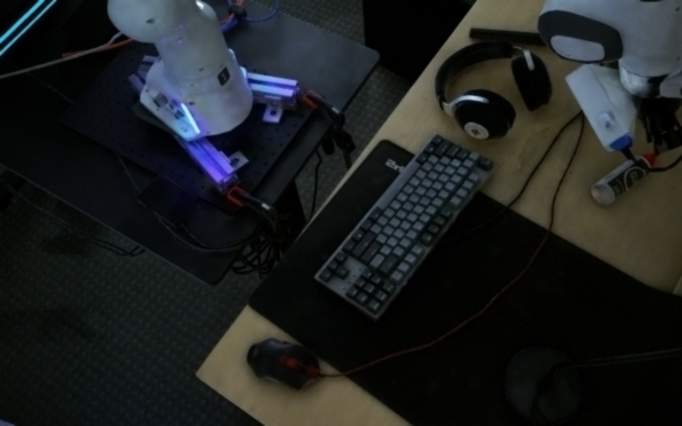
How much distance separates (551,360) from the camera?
40.37 inches

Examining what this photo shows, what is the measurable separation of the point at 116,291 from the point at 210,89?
1.055 m

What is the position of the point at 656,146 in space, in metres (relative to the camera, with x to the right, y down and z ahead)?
(0.475, -0.099, 1.018)

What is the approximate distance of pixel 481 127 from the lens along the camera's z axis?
3.894ft

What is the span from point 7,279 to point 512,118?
162.5cm

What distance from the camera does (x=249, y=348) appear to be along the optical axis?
1083 millimetres

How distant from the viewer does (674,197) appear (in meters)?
1.165

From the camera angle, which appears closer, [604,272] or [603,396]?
[603,396]

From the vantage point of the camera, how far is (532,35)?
1342mm

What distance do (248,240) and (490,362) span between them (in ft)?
1.561

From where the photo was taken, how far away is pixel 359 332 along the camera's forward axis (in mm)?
1095

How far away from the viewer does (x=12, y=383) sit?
190.4 centimetres

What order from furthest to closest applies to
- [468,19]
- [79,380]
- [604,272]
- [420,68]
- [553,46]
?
[420,68]
[79,380]
[468,19]
[604,272]
[553,46]

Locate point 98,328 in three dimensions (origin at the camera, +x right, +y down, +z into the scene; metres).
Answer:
(-0.704, 0.336, 1.961)

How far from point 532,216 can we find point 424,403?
0.375 m

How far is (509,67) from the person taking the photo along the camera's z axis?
52.31 inches

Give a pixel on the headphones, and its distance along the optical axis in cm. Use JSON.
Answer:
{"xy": [474, 120], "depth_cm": 118.6}

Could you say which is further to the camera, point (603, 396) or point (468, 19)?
point (468, 19)
